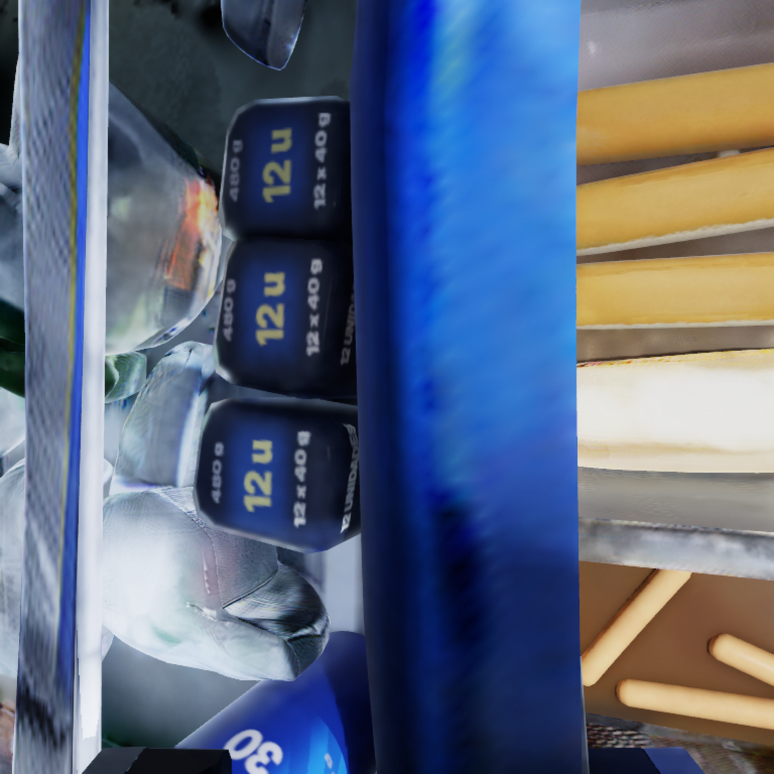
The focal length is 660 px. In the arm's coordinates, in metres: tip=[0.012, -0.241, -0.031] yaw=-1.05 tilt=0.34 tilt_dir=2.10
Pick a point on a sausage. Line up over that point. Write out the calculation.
Sausage: pixel (596, 656)
Where the gripper would land: (481, 652)
Offset right in the image ~ 0.003 m
Offset up in the image ~ -0.113 m
Image right, in the arm's axes = (cos(yaw), sin(yaw)) = (cos(-1.05), sin(-1.05)) = (0.498, -0.867)
Image up, in the arm's axes = (-sin(yaw), cos(yaw)) = (0.867, 0.498)
Move = offset right * image right + offset up * image up = 0.003 * (0.498, -0.867) + (-0.113) * (0.867, 0.498) = (-0.096, -0.059) m
Target = tip + move = (0.012, -0.241) + (-0.096, -0.059) = (-0.084, -0.300) m
Length of the move = sqrt((-0.096)**2 + (-0.059)**2) = 0.113 m
Lined up already (within 0.02 m)? 0.113 >= 0.02, so no
